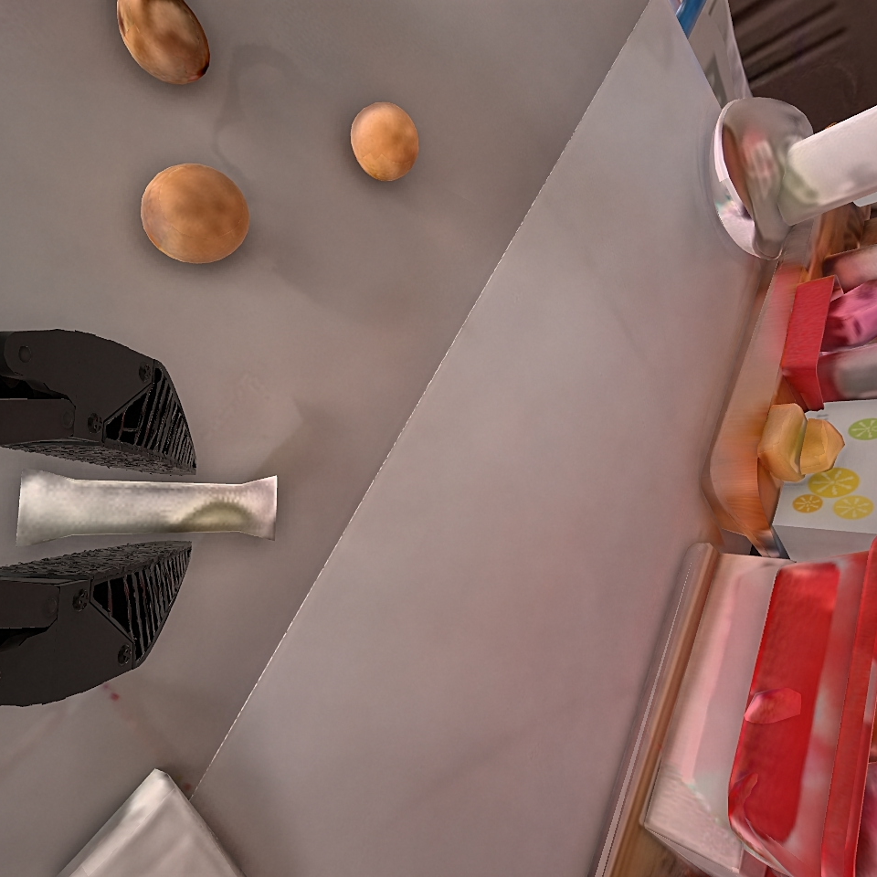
Distance from the claw tips to the red basket near x=809, y=751 is estimated at 330mm.
